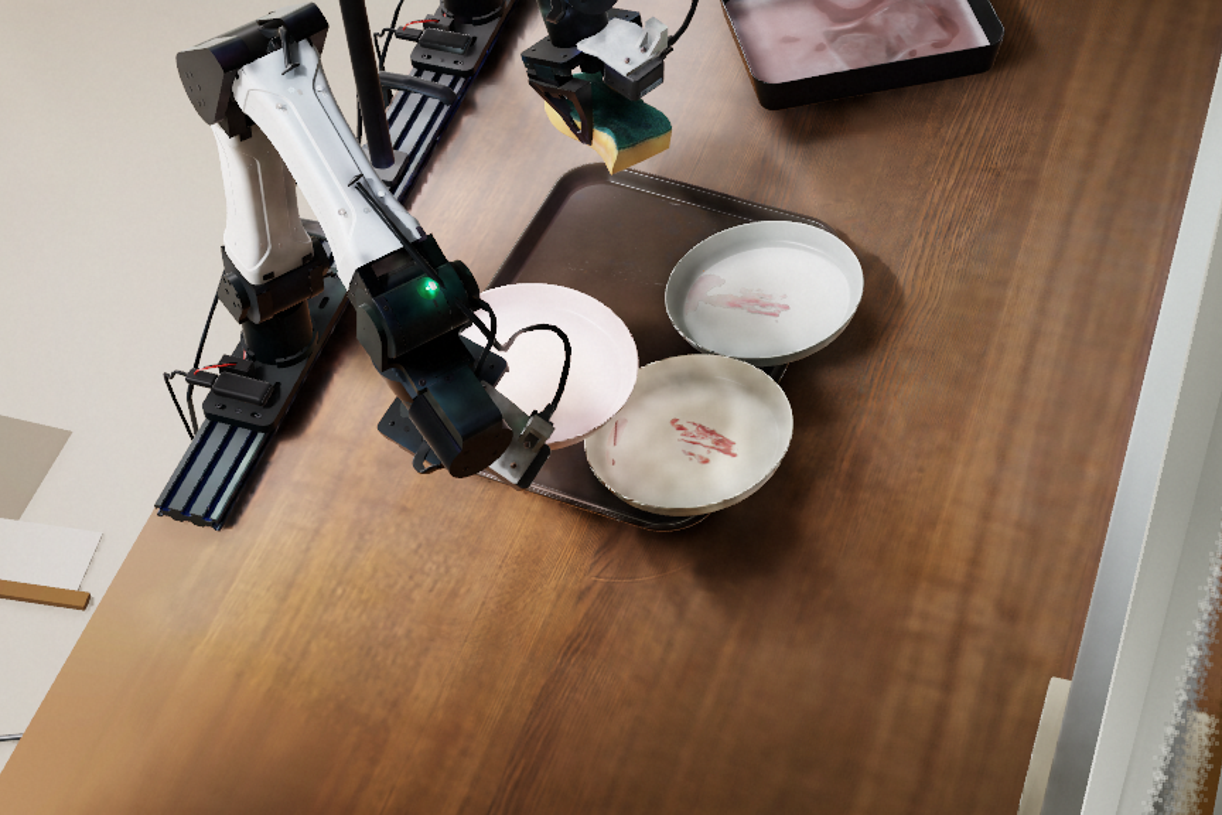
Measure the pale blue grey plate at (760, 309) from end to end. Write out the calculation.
Actual span ≈ 18.4 cm
Opposite edges: (665, 293), (862, 293)
Span in pixels = 862 − 665 = 197 px
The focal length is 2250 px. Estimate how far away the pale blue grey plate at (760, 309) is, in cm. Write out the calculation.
Depth = focal length × actual span ÷ span in pixels = 2250 × 18.4 ÷ 197 = 210.2 cm
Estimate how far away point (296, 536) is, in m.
1.957
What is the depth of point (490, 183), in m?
2.243
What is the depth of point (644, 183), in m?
2.220
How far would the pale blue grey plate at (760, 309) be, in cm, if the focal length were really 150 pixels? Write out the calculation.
Depth = focal length × actual span ÷ span in pixels = 150 × 18.4 ÷ 197 = 14.0 cm
